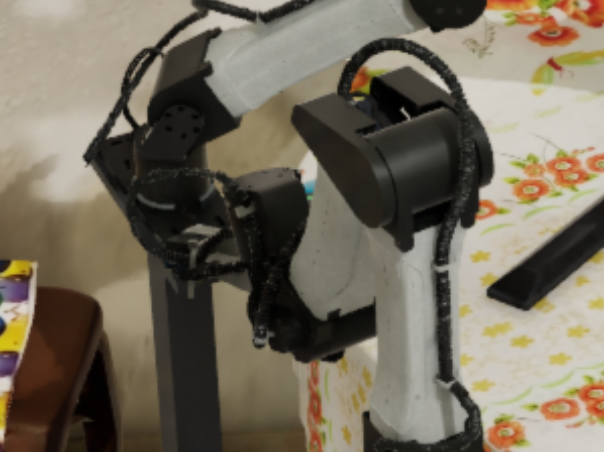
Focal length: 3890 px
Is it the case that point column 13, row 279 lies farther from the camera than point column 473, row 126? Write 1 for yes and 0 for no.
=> 1
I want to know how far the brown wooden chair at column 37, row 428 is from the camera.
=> 3.51 m.
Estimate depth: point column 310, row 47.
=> 3.17 m.
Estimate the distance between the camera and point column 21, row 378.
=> 3.57 m.
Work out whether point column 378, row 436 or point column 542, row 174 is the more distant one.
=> Point column 542, row 174.
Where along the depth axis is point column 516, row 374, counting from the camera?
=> 3.12 m.
